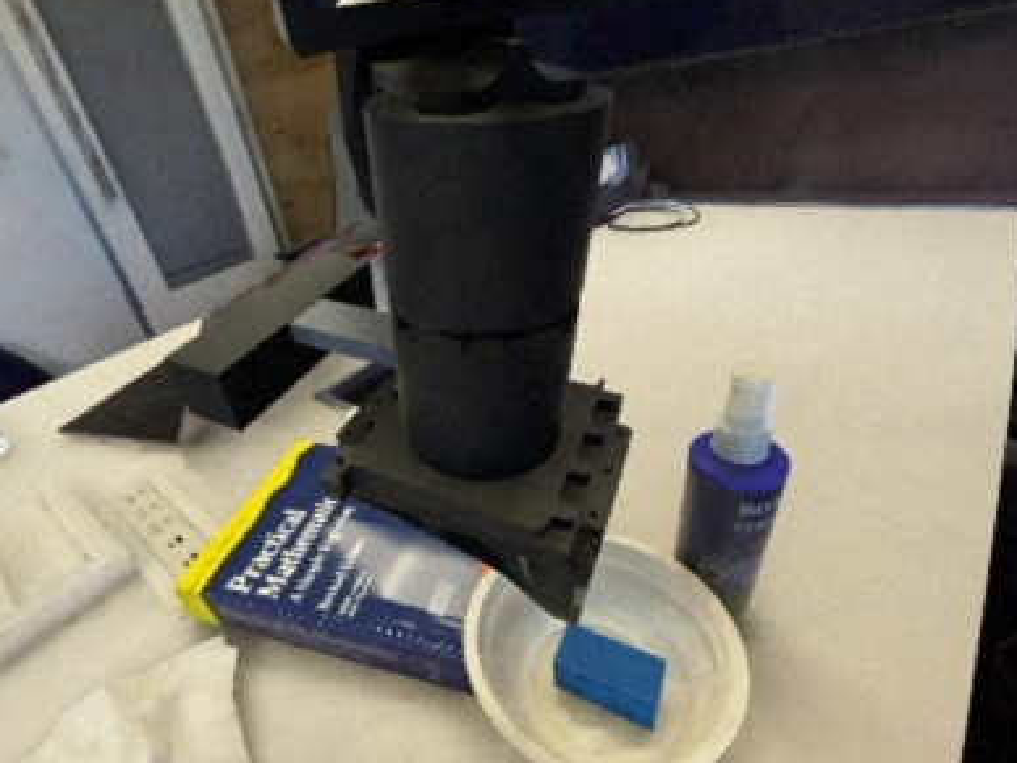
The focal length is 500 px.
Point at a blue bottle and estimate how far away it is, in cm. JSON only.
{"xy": [750, 478], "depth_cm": 26.7}
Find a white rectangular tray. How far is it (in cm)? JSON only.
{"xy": [24, 578], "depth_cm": 47.0}
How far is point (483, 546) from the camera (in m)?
0.211
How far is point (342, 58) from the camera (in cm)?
13.9
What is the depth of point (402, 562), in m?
0.373
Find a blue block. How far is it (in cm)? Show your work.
Pixel: (633, 696)
Opposite edges: (598, 705), (623, 642)
Apparent size = sqrt((623 - 598)^2 + (705 - 642)^2) = 68 px
Physical size ≈ 4.0 cm
Depth = focal length * physical size / apparent size = 500 * 4.0 / 68 = 29.4 cm
